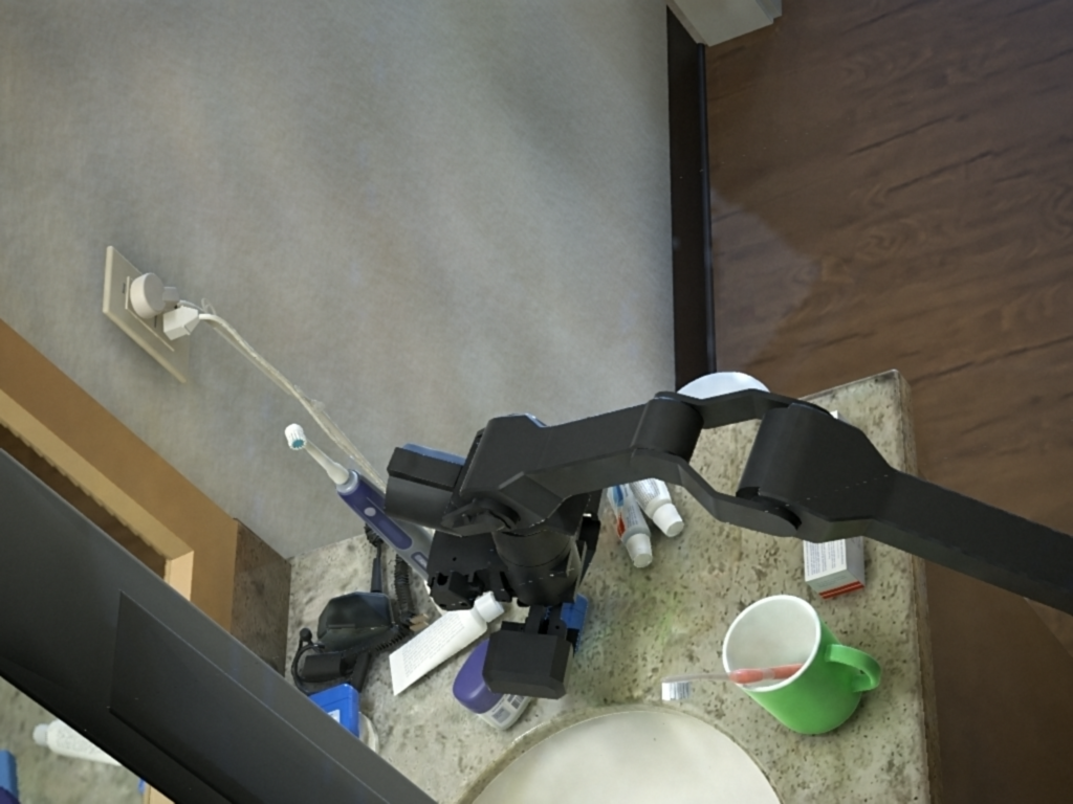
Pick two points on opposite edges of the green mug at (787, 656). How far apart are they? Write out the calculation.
True size ≈ 10.7 cm
Edges: (738, 615), (852, 712)
Size in the image = √((852 − 738)² + (712 − 615)²) = 150 px
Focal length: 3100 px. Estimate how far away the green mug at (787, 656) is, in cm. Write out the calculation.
Distance = focal length × true size ÷ size in the image = 3100 × 10.7 ÷ 150 = 221.1 cm
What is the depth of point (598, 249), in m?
3.444
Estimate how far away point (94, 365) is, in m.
2.441
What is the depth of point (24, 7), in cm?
250.2
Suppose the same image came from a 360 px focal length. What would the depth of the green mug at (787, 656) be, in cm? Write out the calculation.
Distance = focal length × true size ÷ size in the image = 360 × 10.7 ÷ 150 = 25.7 cm
